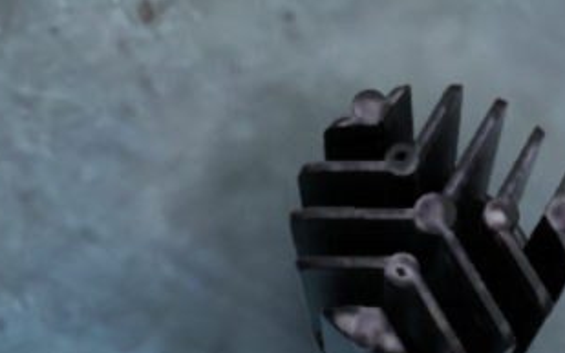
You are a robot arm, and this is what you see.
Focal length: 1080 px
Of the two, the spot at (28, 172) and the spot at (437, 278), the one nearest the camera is the spot at (437, 278).
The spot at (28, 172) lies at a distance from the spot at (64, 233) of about 17 mm.
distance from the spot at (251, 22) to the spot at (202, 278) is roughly 61 mm
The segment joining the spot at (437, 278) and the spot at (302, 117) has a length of 72 mm.
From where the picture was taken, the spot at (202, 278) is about 238 mm away.
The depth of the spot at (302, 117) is 246 mm.
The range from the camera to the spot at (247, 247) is 239 mm.
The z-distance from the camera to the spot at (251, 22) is 253 mm.
